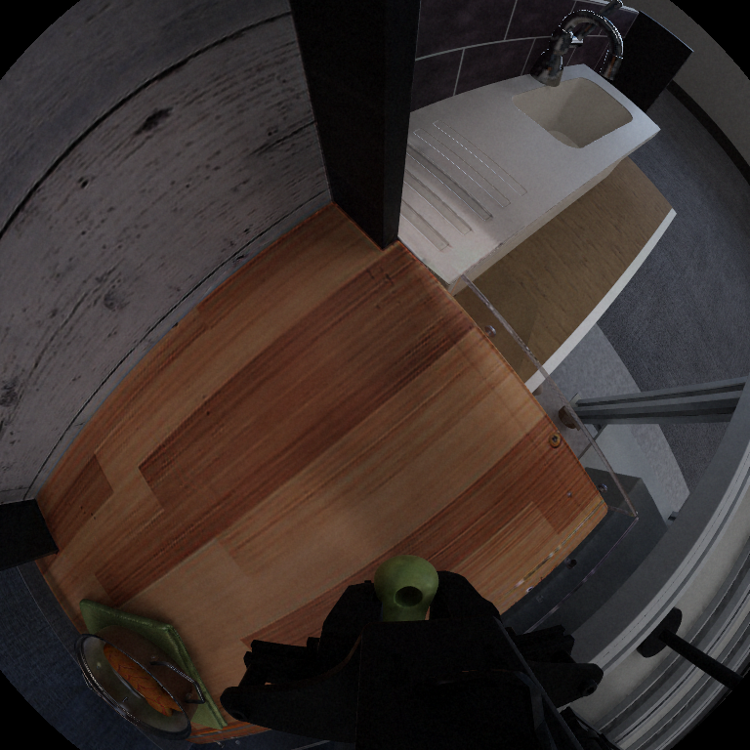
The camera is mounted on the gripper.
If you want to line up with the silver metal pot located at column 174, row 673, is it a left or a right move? Left, as far as I can tell.
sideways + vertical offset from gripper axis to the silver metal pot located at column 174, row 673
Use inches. You'd move 5.5 inches to the left and 3.7 inches down.
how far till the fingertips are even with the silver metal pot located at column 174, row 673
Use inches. 0.8 inches or so.
